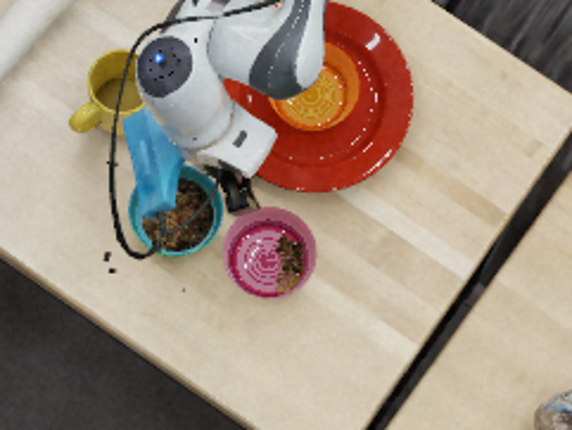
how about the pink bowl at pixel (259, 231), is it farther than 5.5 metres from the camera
No
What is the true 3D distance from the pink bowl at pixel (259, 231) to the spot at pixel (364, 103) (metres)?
I'd say 0.22 metres.
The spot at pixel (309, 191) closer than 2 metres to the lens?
No
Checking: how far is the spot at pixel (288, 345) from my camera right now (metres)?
Somewhere near 3.37 metres.
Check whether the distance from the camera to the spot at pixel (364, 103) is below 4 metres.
Yes
